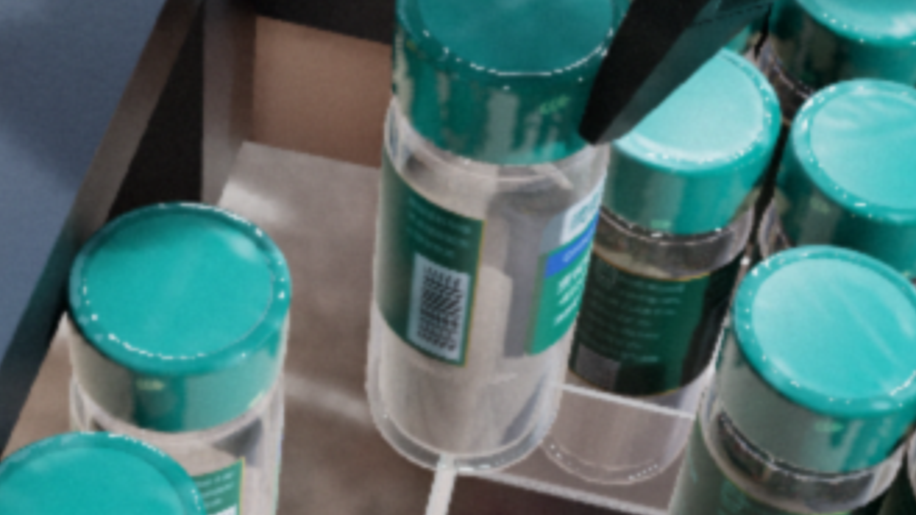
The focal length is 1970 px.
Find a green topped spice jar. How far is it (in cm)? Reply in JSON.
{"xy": [522, 62], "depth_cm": 33.1}
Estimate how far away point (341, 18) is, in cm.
53.0
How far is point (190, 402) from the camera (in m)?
0.361
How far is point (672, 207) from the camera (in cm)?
40.8
